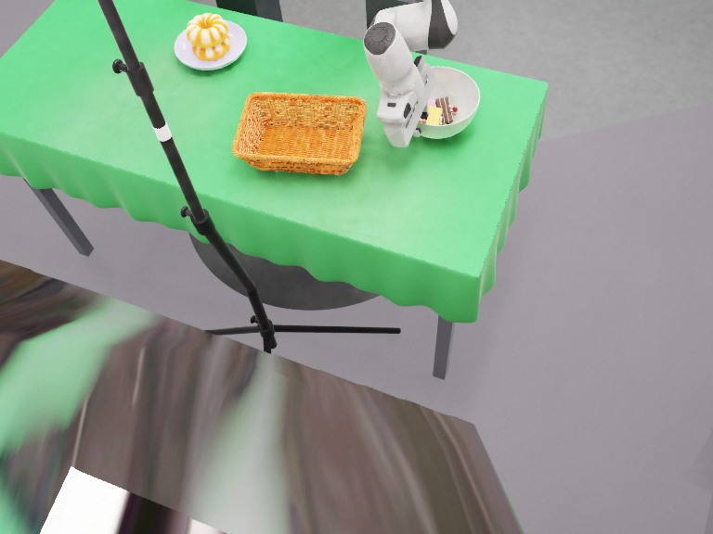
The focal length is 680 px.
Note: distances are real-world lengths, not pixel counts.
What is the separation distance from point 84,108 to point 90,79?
11.3cm

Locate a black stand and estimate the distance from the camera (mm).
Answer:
[201, 220], 1202 mm

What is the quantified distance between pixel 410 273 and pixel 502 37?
5.852ft

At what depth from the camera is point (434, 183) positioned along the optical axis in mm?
1616

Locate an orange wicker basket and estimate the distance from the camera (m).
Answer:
(306, 149), 1.684 m

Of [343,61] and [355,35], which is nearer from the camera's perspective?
[343,61]

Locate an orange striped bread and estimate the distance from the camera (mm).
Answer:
[212,33], 1812 mm

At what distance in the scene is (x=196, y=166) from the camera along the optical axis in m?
1.686

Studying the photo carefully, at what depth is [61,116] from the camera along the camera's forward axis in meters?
1.806

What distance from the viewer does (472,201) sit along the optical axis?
158.1 cm

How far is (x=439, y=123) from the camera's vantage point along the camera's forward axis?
5.467 ft

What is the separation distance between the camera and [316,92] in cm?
179.8

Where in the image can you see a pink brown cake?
[445, 105]

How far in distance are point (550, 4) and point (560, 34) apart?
20.5 centimetres

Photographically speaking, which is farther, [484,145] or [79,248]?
[79,248]

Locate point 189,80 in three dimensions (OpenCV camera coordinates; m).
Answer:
(-0.455, -0.511, 1.850)

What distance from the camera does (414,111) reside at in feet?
4.997

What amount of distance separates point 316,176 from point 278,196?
10.4 cm

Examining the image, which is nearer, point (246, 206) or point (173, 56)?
point (246, 206)

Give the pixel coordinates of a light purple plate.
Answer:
[233,30]

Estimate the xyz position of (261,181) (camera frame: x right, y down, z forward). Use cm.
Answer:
(-23.2, -20.9, 165.0)

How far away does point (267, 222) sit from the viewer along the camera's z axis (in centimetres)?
162.5
